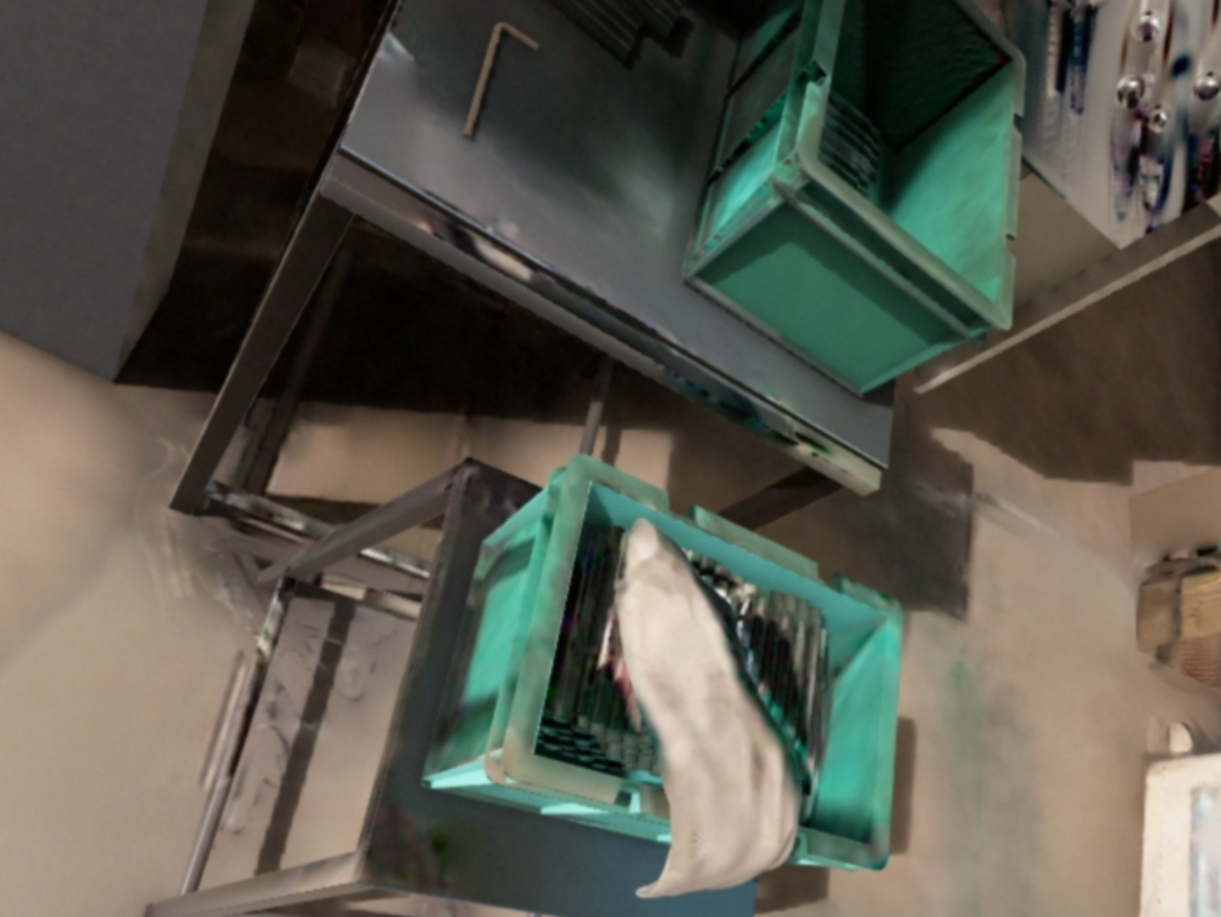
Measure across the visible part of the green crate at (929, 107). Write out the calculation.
Real size ≈ 24.1 cm
Edges: (716, 124), (1019, 197)
Apparent size = √((1019 − 716)² + (197 − 124)²) = 312 px
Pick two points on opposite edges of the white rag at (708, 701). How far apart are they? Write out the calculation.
Real size ≈ 20.2 cm
Edges: (698, 574), (723, 888)
Apparent size = √((723 − 698)² + (888 − 574)²) = 315 px
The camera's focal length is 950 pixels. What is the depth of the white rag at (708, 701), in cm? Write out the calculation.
Depth = focal length × real size ÷ apparent size = 950 × 20.2 ÷ 315 = 60.9 cm
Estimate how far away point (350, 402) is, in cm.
124.2
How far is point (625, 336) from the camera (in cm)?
66.1
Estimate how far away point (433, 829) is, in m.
0.628
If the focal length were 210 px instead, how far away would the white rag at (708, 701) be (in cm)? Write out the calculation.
Depth = focal length × real size ÷ apparent size = 210 × 20.2 ÷ 315 = 13.5 cm
